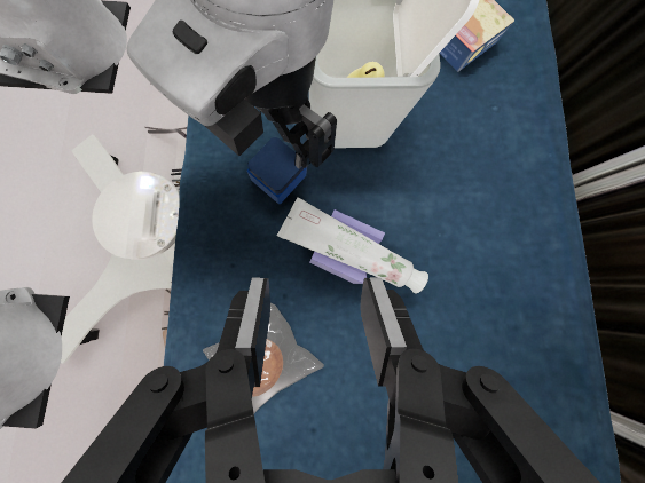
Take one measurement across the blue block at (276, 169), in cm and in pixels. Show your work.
True size ≈ 7.3 cm
Edge pixels: (257, 152), (295, 186)
Apparent size = sqrt((295 - 257)^2 + (186 - 152)^2) = 51 px
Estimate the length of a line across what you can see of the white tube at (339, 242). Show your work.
True size ≈ 17.1 cm
Edge pixels: (287, 216), (409, 277)
Apparent size = sqrt((409 - 287)^2 + (277 - 216)^2) = 136 px
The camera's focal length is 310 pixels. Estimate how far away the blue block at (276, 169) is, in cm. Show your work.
Distance from the camera = focal length * true size / apparent size = 310 * 7.3 / 51 = 44.4 cm
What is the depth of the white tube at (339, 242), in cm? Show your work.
Distance from the camera = focal length * true size / apparent size = 310 * 17.1 / 136 = 39.0 cm
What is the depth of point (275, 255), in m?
0.46
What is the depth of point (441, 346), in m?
0.43
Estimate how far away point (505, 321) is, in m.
0.44
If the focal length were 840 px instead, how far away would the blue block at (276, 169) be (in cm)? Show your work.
Distance from the camera = focal length * true size / apparent size = 840 * 7.3 / 51 = 120.2 cm
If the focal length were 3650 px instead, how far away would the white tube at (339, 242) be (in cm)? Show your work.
Distance from the camera = focal length * true size / apparent size = 3650 * 17.1 / 136 = 458.9 cm
